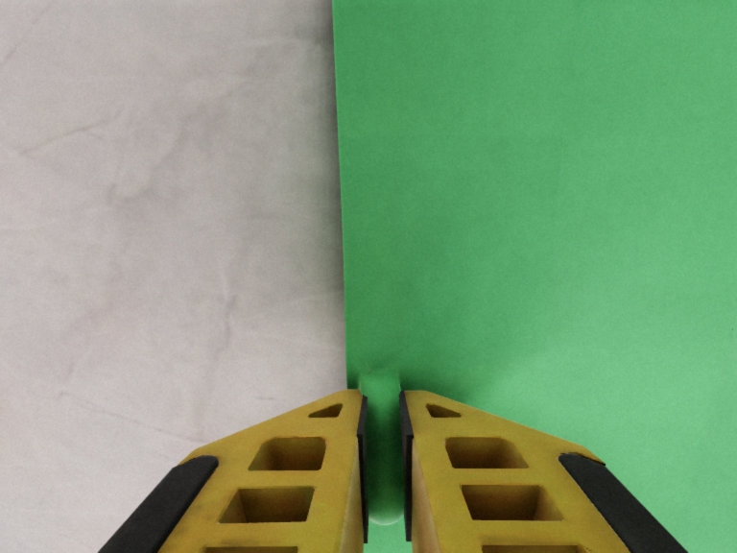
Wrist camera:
Operator: What depth would a depth sensor at the camera report for pixel (x=115, y=402), in millimetres? Number only.
Robot: 131
Operator: Tell me how far into the scene pixel (x=382, y=181) sits, measured from the camera. Use millimetres. Number only.
Robot: 88
Operator: Is it pixel (x=599, y=144) or pixel (x=225, y=287) that's closer to the camera?
Robot: pixel (x=599, y=144)
Operator: Work out how far pixel (x=129, y=214) is from the camera's viewpoint. Use millimetres. Number only.
Robot: 113
